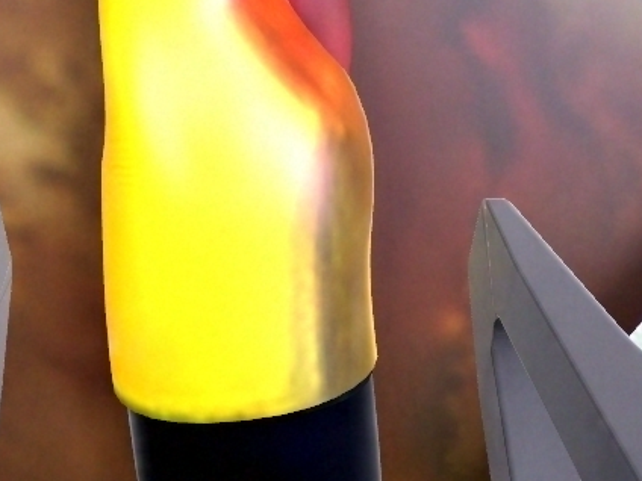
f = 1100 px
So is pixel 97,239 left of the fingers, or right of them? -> Left
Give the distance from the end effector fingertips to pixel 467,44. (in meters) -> About 0.086 m
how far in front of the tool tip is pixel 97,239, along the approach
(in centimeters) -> About 4.8 cm
